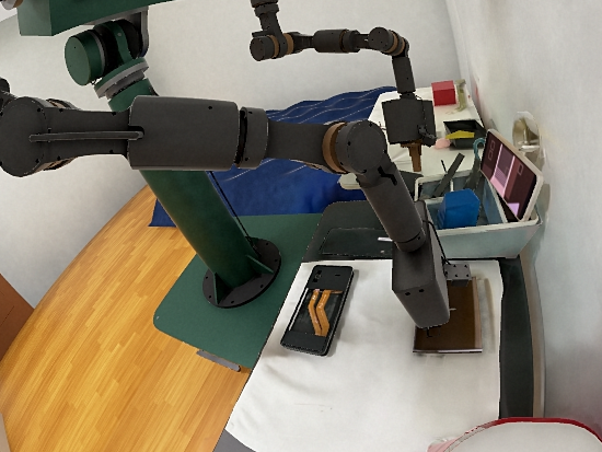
the red box at x=442, y=96 depth value: 0.93 metres
the point at x=568, y=277 depth value: 0.23 metres
the point at x=301, y=25 depth value: 1.86 metres
the point at x=347, y=96 depth value: 2.00 metres
the point at x=18, y=113 depth value: 0.13 metres
the point at x=319, y=429 depth value: 0.32 metres
the point at x=514, y=35 z distance from camera: 0.32 metres
